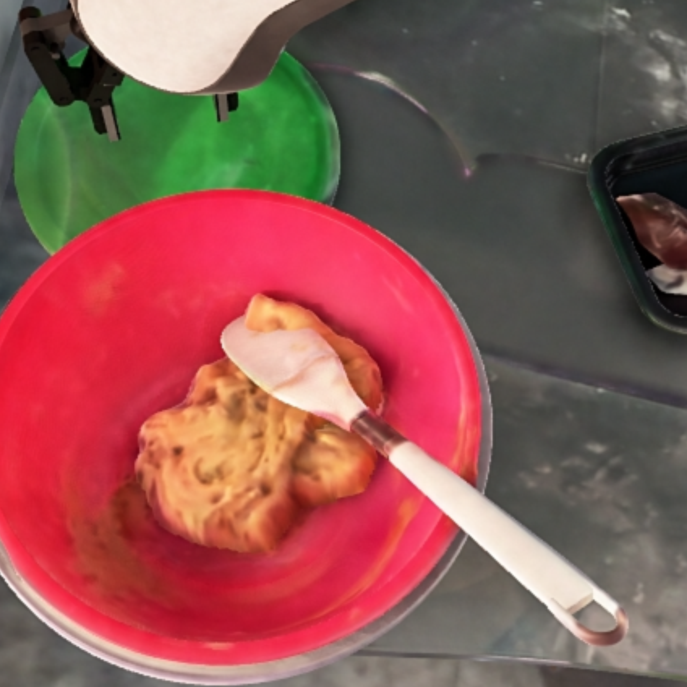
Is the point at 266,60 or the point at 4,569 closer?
the point at 266,60

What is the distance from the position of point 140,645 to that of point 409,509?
16.9cm

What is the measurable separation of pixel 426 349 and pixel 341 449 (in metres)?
0.070

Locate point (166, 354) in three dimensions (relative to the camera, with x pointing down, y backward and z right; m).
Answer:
(0.006, -0.926, -0.098)

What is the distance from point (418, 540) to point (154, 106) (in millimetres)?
350

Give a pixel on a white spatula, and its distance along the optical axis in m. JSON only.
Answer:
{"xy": [550, 576], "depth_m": 0.738}

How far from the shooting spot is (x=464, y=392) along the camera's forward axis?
0.830 metres

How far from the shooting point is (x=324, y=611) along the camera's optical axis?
84.3 centimetres

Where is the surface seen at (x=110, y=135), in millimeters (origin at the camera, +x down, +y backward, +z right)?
(-120, -967, -134)

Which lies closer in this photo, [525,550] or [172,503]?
[525,550]

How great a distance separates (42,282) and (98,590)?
0.519 ft

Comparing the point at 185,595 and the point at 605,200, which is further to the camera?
the point at 605,200

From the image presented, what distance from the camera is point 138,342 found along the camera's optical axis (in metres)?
0.919

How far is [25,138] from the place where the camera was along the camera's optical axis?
1019mm

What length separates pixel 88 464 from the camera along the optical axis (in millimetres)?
898

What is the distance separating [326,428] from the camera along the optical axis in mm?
883

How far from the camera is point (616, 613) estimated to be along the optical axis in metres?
0.719

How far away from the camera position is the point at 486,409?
2.740 ft
